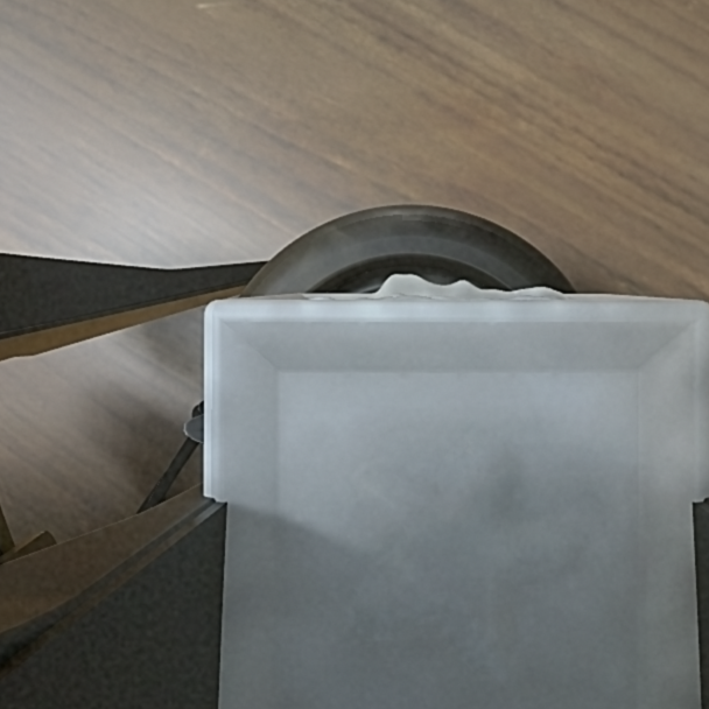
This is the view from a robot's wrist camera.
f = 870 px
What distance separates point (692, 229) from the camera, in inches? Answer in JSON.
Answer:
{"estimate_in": 10.2}
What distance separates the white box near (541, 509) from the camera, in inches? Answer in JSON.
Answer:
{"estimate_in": 3.6}
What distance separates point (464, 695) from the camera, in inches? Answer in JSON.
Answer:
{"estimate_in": 3.6}
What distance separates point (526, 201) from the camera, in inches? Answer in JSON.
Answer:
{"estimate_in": 10.3}
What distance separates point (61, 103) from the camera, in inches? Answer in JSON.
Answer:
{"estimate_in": 10.7}
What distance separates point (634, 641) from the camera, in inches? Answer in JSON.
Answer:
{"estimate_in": 3.6}
